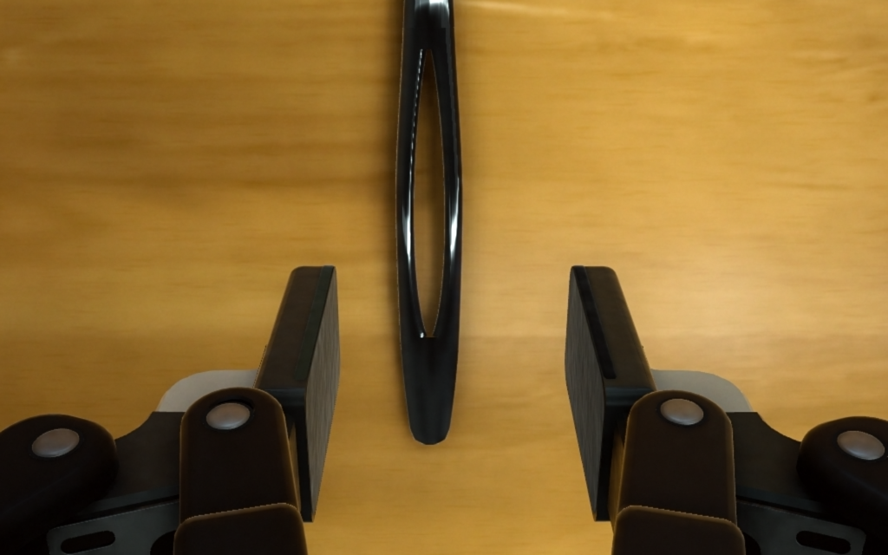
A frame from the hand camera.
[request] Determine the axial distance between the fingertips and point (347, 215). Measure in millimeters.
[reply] 50 millimeters
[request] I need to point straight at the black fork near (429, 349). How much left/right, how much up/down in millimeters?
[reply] left 5 millimeters, down 31 millimeters
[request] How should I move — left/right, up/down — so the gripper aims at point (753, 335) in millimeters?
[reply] right 68 millimeters, down 32 millimeters
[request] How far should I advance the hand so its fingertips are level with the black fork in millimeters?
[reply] 39 millimeters
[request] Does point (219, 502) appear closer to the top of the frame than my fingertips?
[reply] no
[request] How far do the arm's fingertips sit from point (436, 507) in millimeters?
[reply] 83 millimeters
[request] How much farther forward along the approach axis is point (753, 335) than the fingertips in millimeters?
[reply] 46 millimeters
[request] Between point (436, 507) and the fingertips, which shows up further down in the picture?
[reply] point (436, 507)
